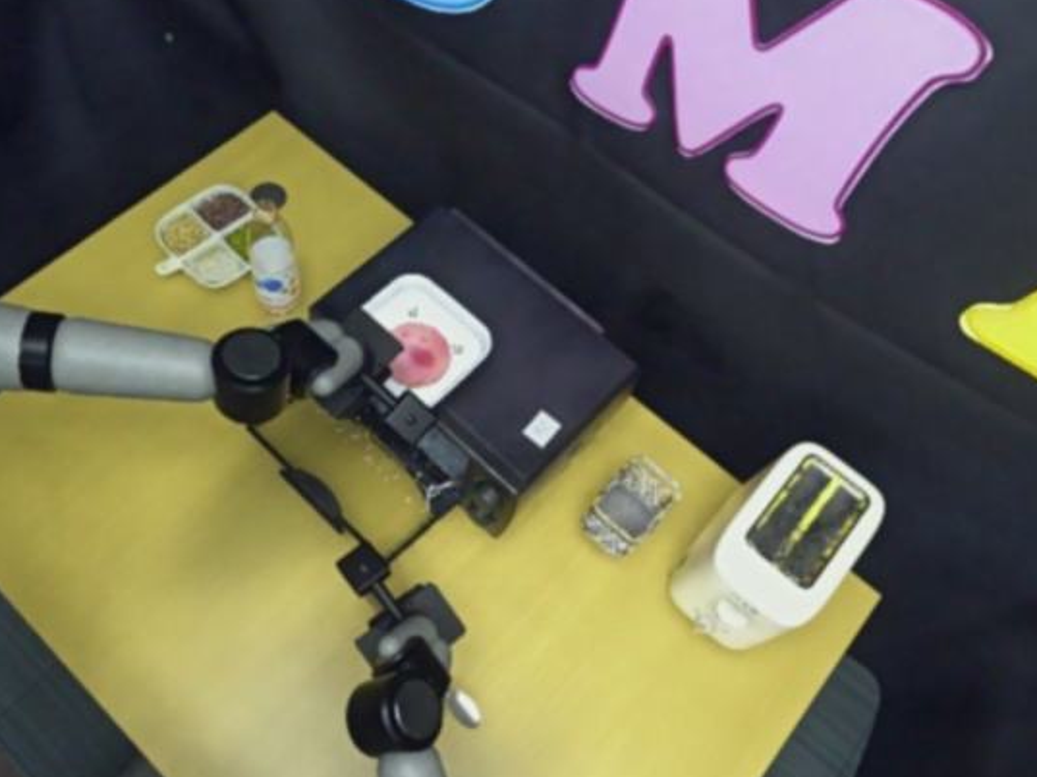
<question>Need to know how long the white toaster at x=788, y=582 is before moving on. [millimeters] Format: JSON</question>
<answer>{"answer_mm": 262}</answer>
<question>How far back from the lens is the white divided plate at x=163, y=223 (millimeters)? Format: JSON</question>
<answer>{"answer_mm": 1234}</answer>
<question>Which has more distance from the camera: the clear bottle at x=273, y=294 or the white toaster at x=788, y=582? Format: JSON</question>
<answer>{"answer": "clear bottle"}</answer>
